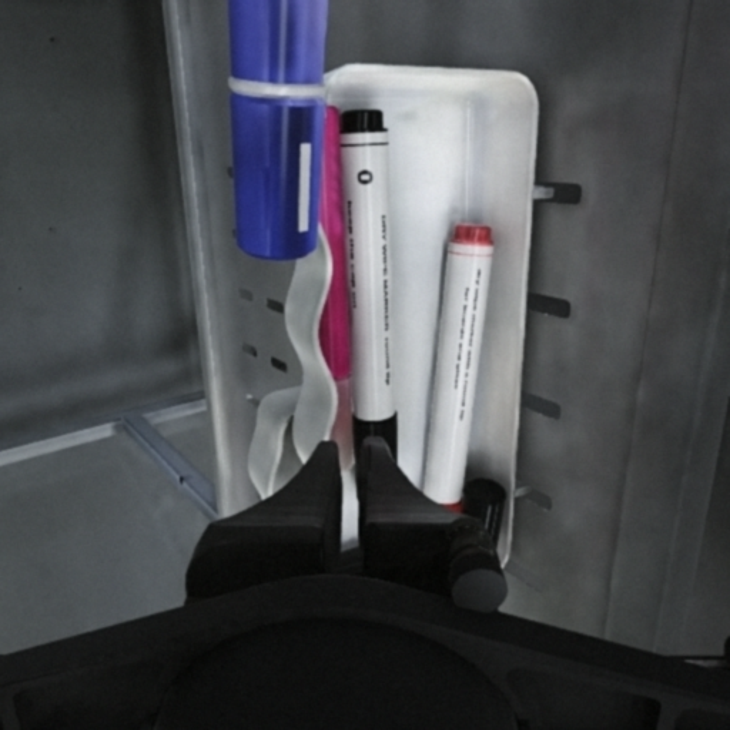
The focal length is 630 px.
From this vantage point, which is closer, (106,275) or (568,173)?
(568,173)

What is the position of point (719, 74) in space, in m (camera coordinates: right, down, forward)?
(0.090, -0.073, 0.160)

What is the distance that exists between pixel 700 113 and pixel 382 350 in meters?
0.116

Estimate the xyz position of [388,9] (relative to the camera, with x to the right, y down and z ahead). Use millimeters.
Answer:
(10, -148, 263)

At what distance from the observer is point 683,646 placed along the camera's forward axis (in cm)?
57.7

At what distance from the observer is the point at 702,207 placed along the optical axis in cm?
17.0

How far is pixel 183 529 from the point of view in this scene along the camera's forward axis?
95.4 centimetres

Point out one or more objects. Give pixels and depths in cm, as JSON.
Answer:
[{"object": "white marker", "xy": [365, 184], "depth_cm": 20.1}]

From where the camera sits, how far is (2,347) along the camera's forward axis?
0.741 metres

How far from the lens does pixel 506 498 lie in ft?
0.857

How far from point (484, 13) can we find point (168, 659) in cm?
22.6

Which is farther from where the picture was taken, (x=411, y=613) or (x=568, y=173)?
(x=568, y=173)

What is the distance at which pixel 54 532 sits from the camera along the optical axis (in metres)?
0.837

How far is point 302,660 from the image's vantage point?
82 mm

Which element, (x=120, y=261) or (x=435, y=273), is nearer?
(x=435, y=273)

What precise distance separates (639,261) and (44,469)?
2.633 feet

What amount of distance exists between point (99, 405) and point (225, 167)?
0.522m

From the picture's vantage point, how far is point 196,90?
421mm
